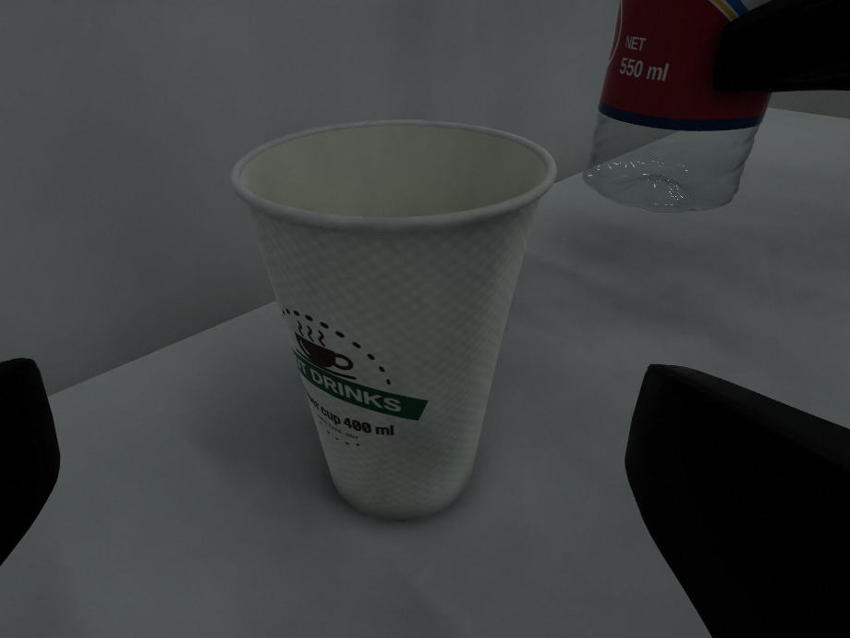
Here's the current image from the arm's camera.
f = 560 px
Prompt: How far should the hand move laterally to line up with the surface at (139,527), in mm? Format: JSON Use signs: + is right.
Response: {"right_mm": -82}

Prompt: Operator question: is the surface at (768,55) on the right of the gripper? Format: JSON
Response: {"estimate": true}

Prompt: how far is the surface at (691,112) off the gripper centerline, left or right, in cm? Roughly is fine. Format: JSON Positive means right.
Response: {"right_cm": 12}

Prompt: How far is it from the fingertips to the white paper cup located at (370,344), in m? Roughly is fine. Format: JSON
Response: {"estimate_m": 0.05}

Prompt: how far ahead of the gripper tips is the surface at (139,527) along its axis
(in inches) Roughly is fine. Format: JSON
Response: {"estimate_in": 3}

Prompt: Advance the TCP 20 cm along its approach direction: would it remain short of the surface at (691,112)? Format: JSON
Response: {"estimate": false}

